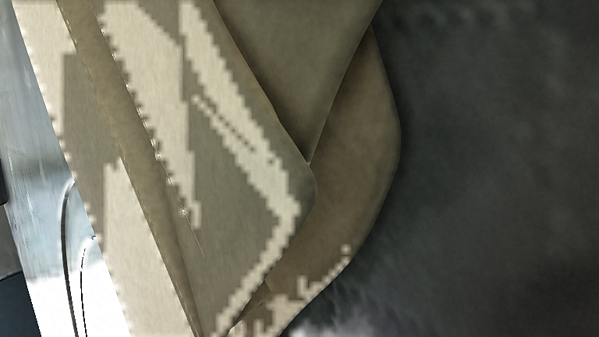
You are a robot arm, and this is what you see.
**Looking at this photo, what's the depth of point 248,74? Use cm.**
10.3 centimetres

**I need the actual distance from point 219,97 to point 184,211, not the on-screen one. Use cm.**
3.5 centimetres

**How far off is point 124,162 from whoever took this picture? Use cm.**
15.7 centimetres

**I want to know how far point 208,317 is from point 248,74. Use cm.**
5.6 centimetres

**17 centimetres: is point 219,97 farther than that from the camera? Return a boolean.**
false

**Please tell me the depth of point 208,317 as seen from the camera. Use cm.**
12.9 centimetres

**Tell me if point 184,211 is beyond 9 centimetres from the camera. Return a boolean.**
true

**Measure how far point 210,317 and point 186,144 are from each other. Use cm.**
3.8 centimetres

